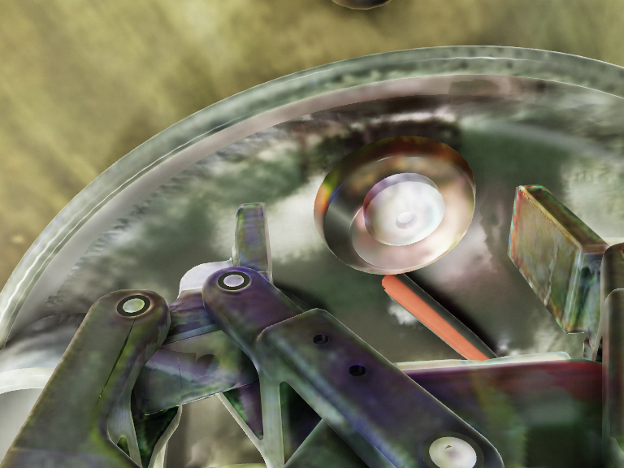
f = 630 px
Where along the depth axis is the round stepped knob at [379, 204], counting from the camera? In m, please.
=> 0.166m.
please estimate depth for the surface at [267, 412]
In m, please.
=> 0.105m.
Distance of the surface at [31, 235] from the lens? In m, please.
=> 0.201m.
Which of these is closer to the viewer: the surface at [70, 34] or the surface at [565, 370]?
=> The surface at [565, 370].
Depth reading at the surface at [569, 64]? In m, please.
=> 0.147m.
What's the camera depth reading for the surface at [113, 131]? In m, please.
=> 0.190m.
